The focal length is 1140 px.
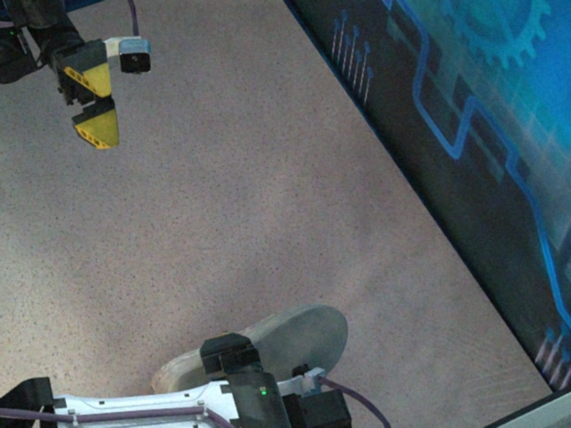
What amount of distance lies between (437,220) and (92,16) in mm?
679

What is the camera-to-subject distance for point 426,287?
5.423 ft

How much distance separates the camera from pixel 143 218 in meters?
1.70

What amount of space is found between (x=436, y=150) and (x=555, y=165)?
0.31 metres

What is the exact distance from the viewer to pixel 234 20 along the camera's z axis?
1923 mm

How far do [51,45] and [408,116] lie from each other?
0.53 metres

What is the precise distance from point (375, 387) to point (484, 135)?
1.229 ft

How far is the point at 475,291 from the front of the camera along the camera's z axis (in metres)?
1.65

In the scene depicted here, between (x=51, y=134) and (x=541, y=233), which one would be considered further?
(x=51, y=134)

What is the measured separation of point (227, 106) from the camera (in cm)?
182.1

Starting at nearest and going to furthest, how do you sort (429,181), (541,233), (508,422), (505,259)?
(508,422)
(541,233)
(505,259)
(429,181)

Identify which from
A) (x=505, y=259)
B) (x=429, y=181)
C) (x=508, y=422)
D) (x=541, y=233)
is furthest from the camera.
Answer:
(x=429, y=181)

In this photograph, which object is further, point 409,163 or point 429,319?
point 409,163

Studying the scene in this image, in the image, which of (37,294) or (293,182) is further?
(293,182)

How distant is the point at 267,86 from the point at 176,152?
196 mm

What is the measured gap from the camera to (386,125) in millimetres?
1780

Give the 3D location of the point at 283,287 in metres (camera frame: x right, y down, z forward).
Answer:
(-0.003, 0.106, 1.643)

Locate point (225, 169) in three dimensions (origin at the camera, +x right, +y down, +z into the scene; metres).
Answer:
(-0.093, -0.068, 1.753)

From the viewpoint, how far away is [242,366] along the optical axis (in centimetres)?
128.8

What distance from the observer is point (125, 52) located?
1.49 meters

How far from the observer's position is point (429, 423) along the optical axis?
1.54 metres

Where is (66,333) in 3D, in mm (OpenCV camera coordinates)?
(-306, 167, 1588)

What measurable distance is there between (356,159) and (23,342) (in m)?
0.58
